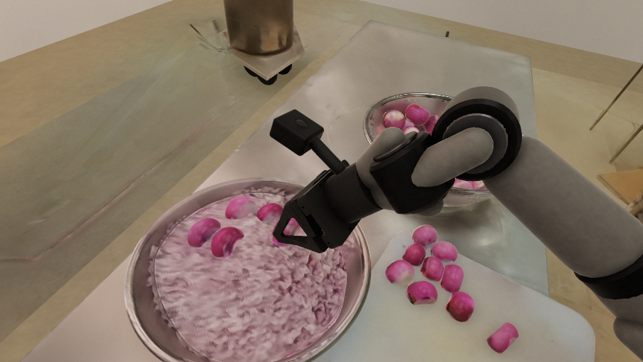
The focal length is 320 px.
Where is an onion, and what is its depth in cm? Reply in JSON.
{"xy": [457, 303], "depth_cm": 49.7}
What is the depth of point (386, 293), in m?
0.52
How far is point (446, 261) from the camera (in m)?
0.57
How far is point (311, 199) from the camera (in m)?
0.32
